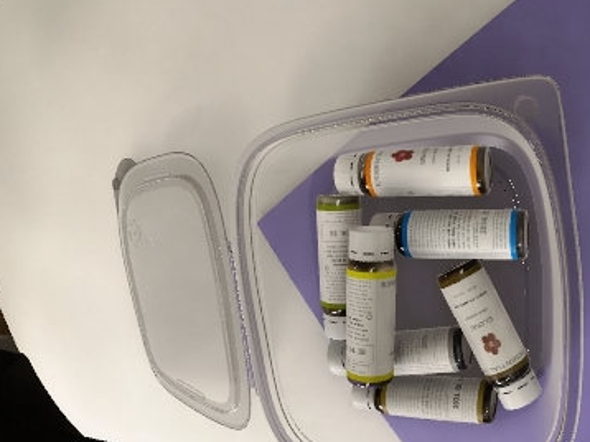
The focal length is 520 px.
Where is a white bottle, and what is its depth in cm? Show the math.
Pixel: (435, 238)
Endpoints: (461, 209), (461, 258)
Apparent size = 258 − 209 = 49 px
True size ≈ 2.3 cm
Depth = focal length × true size ÷ apparent size = 520 × 2.3 ÷ 49 = 24.4 cm
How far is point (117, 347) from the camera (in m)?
0.400
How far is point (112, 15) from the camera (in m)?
0.365
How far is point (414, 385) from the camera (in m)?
0.260
